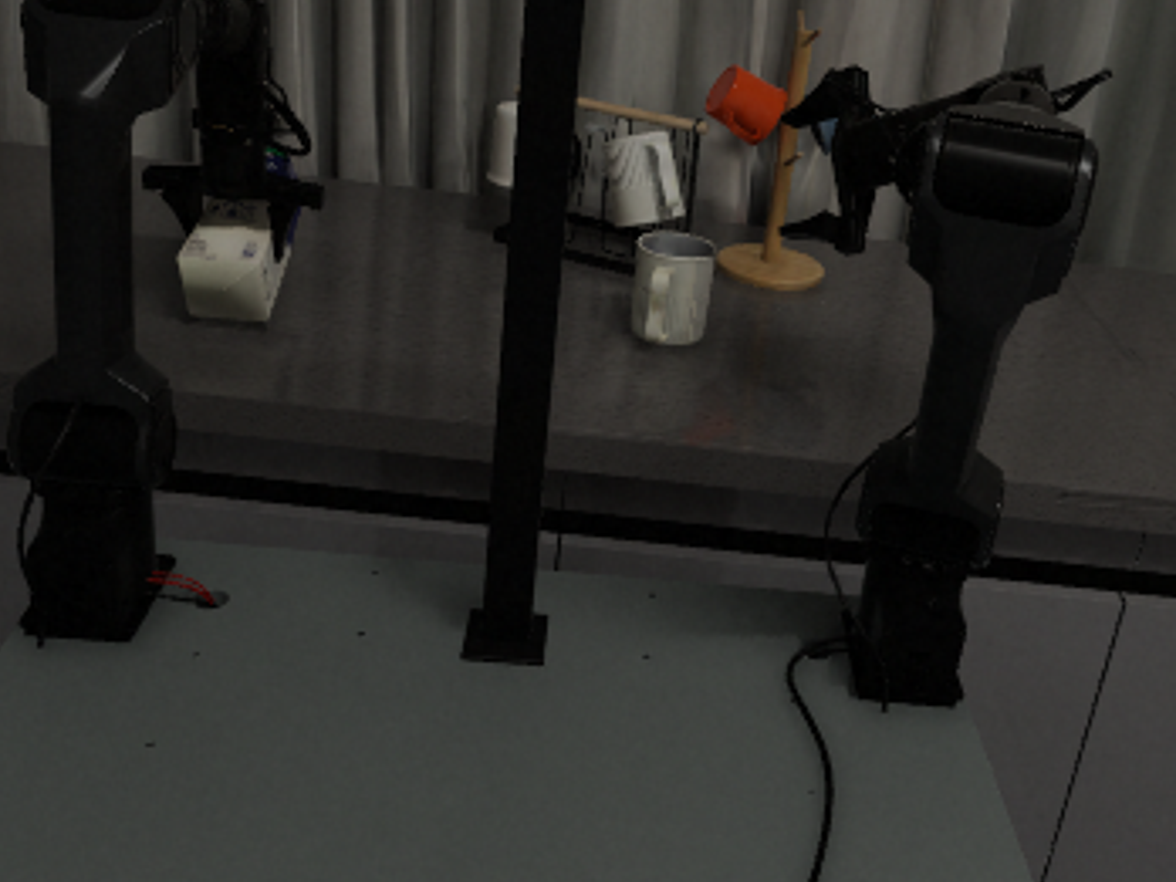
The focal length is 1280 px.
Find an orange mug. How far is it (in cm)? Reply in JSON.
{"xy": [758, 109], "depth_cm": 143.7}
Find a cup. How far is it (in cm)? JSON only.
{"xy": [667, 319], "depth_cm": 127.9}
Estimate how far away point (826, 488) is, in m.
1.11
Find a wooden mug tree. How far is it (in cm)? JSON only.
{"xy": [765, 272], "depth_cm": 150.1}
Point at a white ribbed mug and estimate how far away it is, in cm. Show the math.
Location: (637, 177)
Endpoints: (633, 135), (651, 222)
Apparent span = √((651 − 633)² + (222 − 135)²) = 89 px
True span ≈ 9.7 cm
Distance from the camera = focal length × true span ÷ apparent span = 1280 × 9.7 ÷ 89 = 139.5 cm
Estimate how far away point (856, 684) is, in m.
0.93
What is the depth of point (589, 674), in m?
0.92
